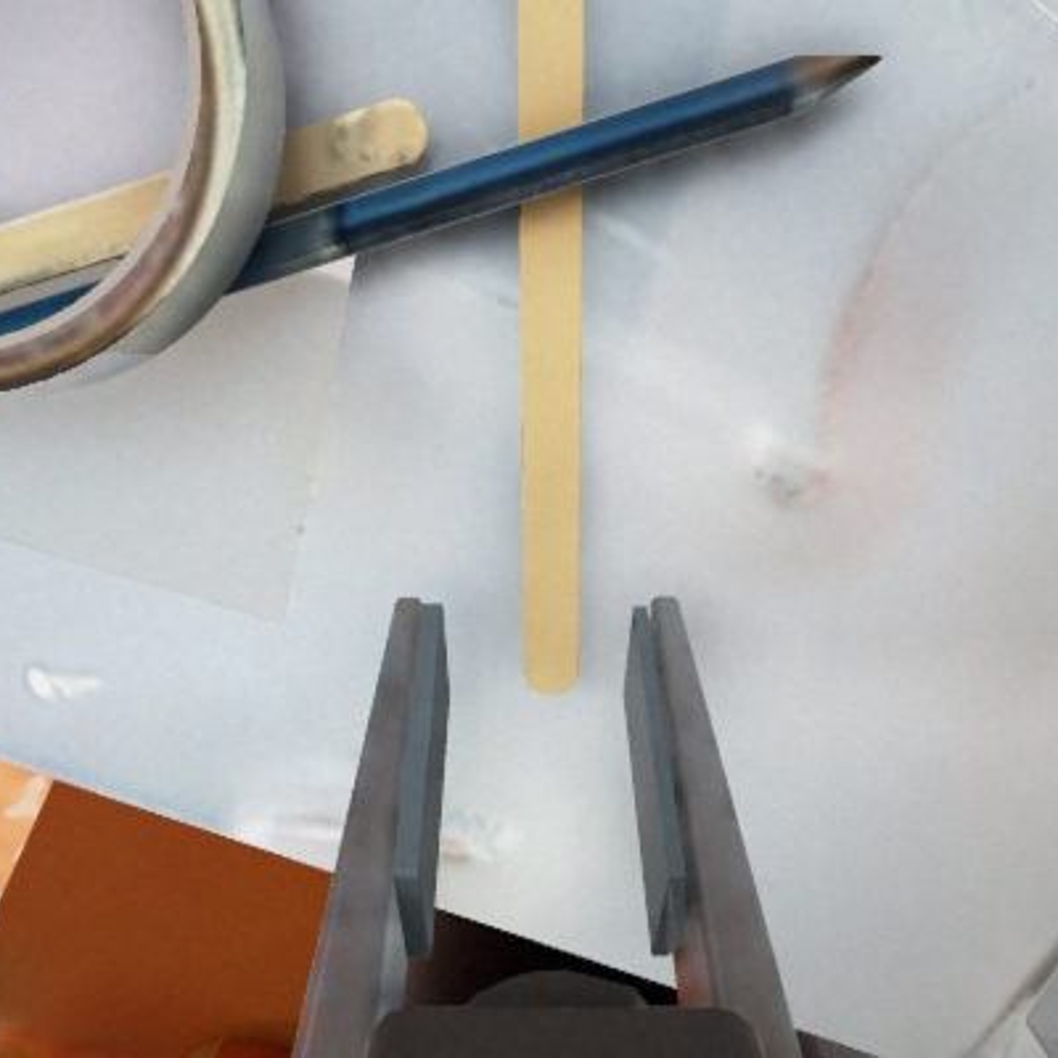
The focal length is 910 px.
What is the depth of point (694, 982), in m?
0.10
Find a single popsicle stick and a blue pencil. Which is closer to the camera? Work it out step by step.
Single popsicle stick: pixel (546, 630), depth ≈ 15.9 cm
Blue pencil: pixel (572, 157), depth ≈ 12.9 cm
Compare the depths: 12.9 < 15.9
Closer: blue pencil
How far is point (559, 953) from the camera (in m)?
0.25
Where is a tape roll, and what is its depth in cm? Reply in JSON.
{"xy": [199, 239], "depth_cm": 11.6}
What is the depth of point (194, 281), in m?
0.12
